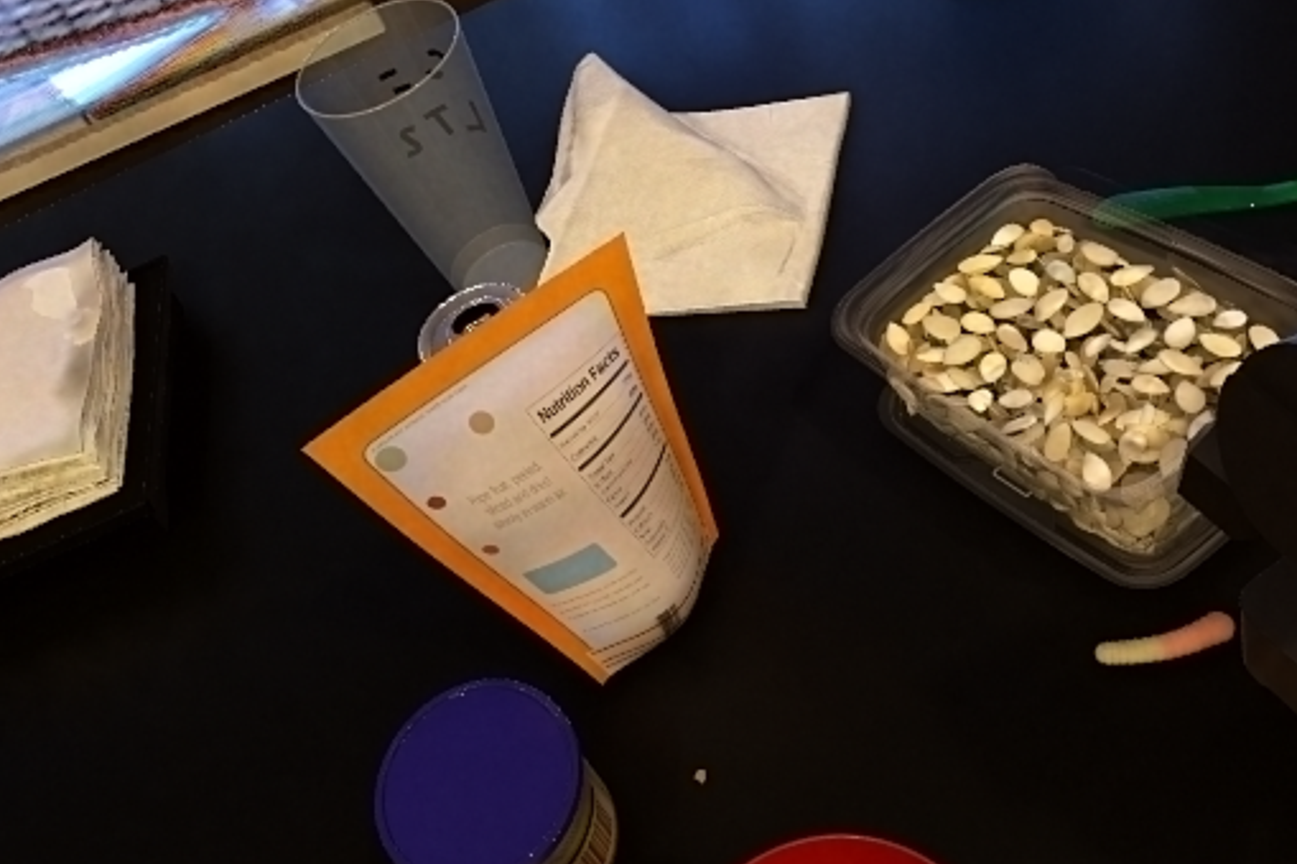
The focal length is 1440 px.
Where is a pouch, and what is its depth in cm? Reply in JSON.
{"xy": [592, 536], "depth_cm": 60.3}
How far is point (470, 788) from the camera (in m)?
0.571
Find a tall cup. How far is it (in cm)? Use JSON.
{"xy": [380, 95], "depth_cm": 80.5}
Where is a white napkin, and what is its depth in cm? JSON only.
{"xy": [747, 187], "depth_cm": 81.1}
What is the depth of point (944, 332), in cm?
65.0
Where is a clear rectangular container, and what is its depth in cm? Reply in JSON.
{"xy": [1282, 296], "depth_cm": 58.9}
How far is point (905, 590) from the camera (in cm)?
63.7
